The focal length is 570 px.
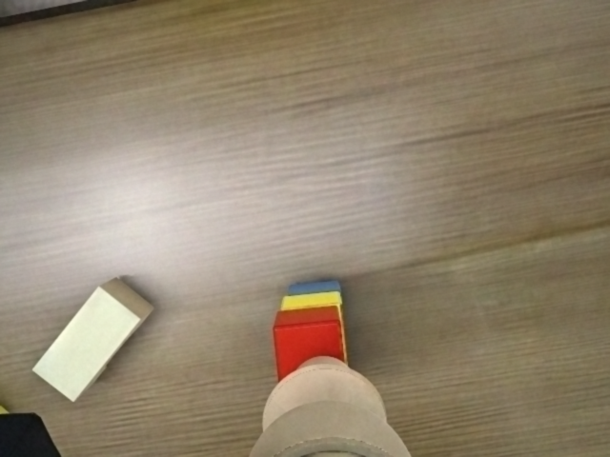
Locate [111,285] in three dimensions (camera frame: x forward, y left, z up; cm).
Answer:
(32.4, 11.0, -3.2)

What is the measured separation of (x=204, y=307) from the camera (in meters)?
0.341

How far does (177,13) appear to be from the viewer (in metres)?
0.325

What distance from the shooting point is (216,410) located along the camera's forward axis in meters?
0.347

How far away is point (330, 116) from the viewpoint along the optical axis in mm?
330

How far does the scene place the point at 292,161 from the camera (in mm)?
332

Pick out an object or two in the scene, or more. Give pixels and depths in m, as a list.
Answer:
- blue block (333, 287): 0.320 m
- cream wooden block (107, 327): 0.313 m
- red block (318, 339): 0.251 m

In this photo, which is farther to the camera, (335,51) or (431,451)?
(431,451)

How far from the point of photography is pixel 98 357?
1.032 ft

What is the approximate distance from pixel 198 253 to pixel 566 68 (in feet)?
0.780

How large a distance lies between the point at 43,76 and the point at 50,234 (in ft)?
0.301

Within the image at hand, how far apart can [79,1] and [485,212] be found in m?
0.263

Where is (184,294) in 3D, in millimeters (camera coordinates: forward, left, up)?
(340, 72, -39)

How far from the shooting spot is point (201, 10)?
325 mm

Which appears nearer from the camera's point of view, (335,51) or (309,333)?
(309,333)

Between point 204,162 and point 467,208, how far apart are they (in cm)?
15.6

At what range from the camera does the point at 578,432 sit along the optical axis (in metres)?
0.346

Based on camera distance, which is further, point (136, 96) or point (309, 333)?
point (136, 96)
